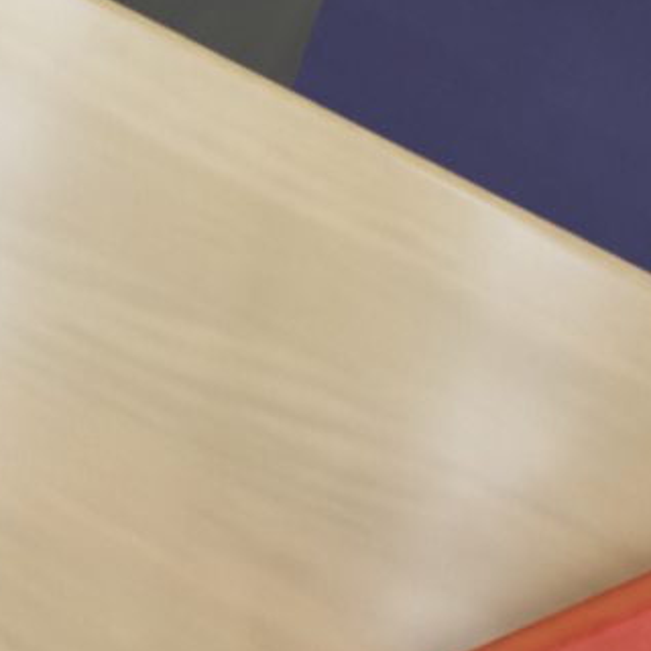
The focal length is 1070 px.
Check whether the distance from the camera to the surface at 426,377 is below 17 inches. (yes/no) -> Yes
From where this photo was taken, how far away is the surface at 342,308? Round it. Write numbers in words. -> Nine inches
Guess how far the surface at 165,348 is from the lens. Round it. Write numbers in words. -> Nine inches
How far away from the viewer does the surface at 340,564 sit? Round it. Write numbers in words. -> Eight inches
